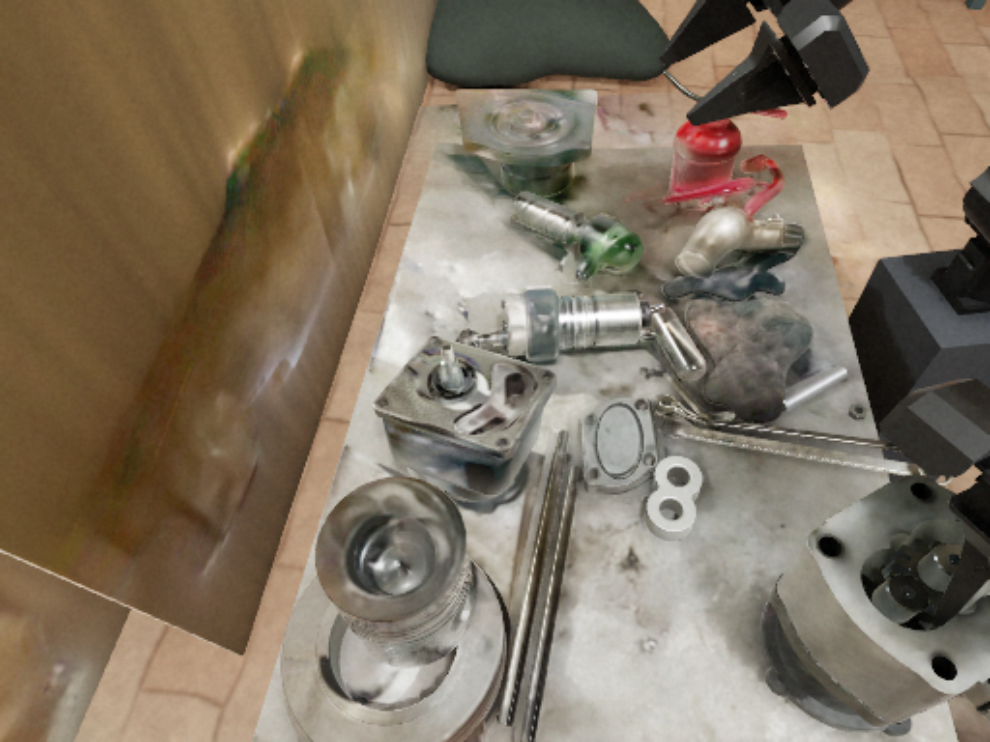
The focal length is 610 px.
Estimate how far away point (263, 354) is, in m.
0.772
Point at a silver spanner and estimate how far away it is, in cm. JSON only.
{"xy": [679, 428], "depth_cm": 59.5}
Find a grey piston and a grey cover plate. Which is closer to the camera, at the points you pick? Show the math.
Grey piston: at (401, 609), depth ≈ 36.4 cm
Grey cover plate: at (606, 462), depth ≈ 56.6 cm
Comparison: 36.4 < 56.6
Closer to the camera: grey piston
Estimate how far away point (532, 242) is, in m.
0.794
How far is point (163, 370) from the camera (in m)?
0.574
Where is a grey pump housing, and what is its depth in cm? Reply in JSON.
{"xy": [890, 684], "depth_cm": 30.8}
